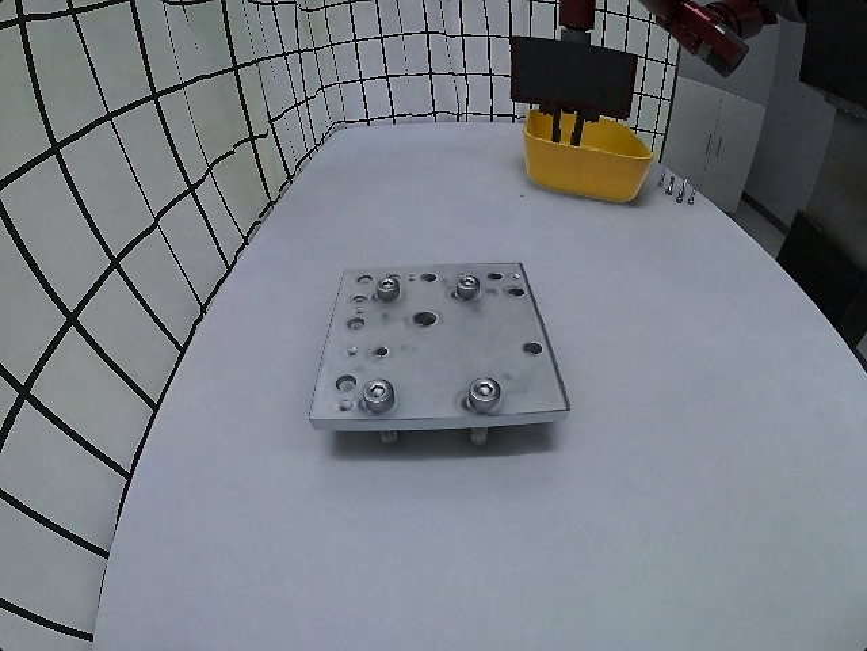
- the silver metal mounting board at 416,320 width estimate: 11.6cm
- the silver metal mounting board at 416,320 distance from lens: 19.9cm
